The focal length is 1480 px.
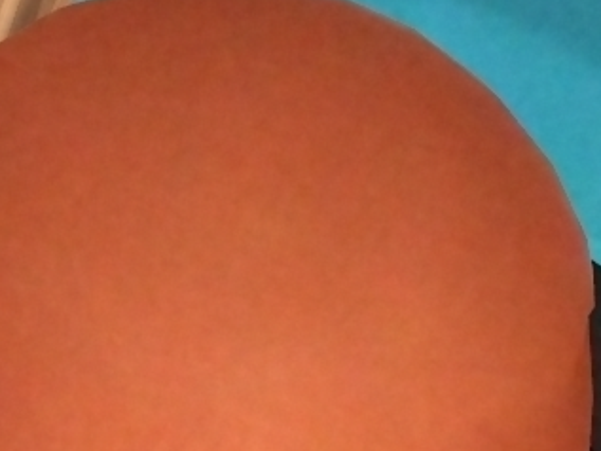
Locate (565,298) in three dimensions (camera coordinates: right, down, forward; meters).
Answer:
(0.018, 0.005, 0.100)

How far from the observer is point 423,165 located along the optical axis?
3.68 inches

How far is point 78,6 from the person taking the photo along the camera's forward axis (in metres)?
0.103

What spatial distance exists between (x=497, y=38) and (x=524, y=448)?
8.45 inches

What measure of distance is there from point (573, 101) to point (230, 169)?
231mm

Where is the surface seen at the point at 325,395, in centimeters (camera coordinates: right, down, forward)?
(0.1, 1.0, 8.8)

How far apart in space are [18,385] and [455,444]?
0.027m

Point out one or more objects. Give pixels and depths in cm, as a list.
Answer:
- orange fruit [80, 402]: 8.7 cm

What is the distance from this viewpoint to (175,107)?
9.1 centimetres

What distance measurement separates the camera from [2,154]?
9.2 centimetres

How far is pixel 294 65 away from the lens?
94 mm

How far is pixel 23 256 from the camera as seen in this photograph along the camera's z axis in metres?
0.089

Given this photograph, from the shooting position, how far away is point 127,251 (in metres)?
0.087

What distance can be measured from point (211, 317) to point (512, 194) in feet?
0.078

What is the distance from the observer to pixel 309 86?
93 mm
